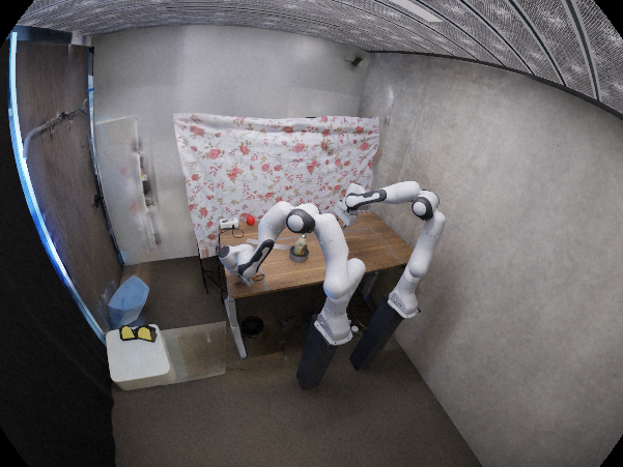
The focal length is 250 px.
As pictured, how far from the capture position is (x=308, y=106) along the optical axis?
89.64 inches

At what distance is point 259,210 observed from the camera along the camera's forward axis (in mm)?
1949

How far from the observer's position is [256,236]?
1817 mm

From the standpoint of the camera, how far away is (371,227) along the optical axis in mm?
2194

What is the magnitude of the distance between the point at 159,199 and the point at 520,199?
2.96 m

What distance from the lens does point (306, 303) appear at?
2.47 metres

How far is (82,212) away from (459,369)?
127.24 inches

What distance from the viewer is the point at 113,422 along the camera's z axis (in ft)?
3.52

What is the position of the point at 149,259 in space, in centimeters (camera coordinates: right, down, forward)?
(-187.7, 29.4, 251.0)

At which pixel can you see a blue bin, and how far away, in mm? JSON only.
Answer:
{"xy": [123, 310], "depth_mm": 1512}

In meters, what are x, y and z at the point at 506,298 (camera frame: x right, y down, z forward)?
(1.230, 0.408, 1.225)

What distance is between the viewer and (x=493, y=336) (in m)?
1.29

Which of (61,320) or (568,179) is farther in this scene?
(61,320)

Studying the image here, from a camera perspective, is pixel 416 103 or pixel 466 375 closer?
pixel 466 375

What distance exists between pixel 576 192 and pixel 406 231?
1417mm

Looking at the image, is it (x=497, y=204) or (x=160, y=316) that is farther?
(x=160, y=316)

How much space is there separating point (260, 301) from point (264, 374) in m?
0.78

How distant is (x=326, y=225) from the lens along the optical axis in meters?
1.02
